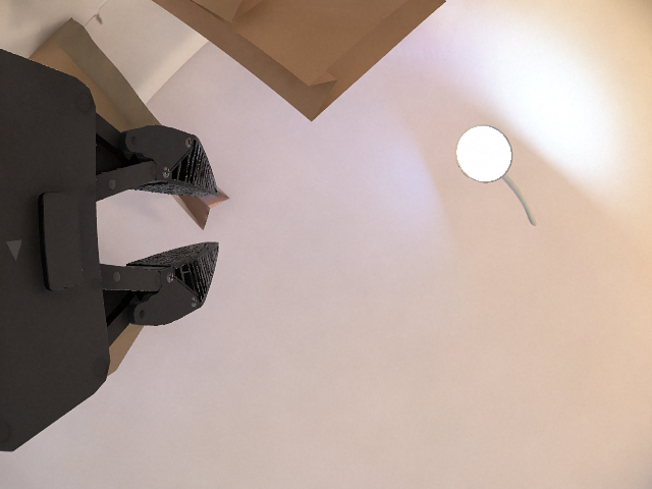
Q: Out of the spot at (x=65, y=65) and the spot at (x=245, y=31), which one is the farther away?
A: Of the spot at (x=65, y=65) and the spot at (x=245, y=31), the more remote from the camera is the spot at (x=65, y=65).
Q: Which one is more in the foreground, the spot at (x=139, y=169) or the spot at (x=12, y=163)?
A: The nearer to the camera, of the spot at (x=139, y=169) and the spot at (x=12, y=163), is the spot at (x=12, y=163).
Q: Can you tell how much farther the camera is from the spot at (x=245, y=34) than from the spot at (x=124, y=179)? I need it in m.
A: The depth of the spot at (x=245, y=34) minus the depth of the spot at (x=124, y=179) comes out to 0.096 meters.
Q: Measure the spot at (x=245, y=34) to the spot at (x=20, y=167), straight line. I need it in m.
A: The estimated distance from the spot at (x=20, y=167) to the spot at (x=245, y=34) is 0.199 meters.
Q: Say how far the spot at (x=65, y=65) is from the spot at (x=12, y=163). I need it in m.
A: The estimated distance from the spot at (x=12, y=163) to the spot at (x=65, y=65) is 0.346 meters.
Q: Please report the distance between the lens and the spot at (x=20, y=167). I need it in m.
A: Seen from the camera, the spot at (x=20, y=167) lies at a depth of 0.044 meters.
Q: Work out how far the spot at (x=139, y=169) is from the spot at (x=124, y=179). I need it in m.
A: A straight line from the spot at (x=139, y=169) to the spot at (x=124, y=179) would be 0.009 meters long.
